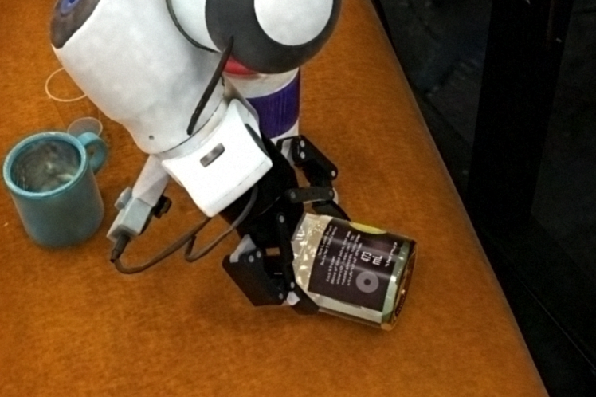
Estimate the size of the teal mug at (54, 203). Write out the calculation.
Real size ≈ 11.3 cm
Edges: (53, 247), (56, 131)
Size in the image = √((56 - 53)² + (247 - 131)²) = 116 px
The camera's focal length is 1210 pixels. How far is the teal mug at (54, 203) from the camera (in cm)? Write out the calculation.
Distance = focal length · real size / size in the image = 1210 · 11.3 / 116 = 117.9 cm
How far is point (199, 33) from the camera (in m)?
0.897
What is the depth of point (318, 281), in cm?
104.6
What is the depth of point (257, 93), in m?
1.106
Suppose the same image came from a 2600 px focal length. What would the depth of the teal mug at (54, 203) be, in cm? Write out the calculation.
Distance = focal length · real size / size in the image = 2600 · 11.3 / 116 = 253.3 cm
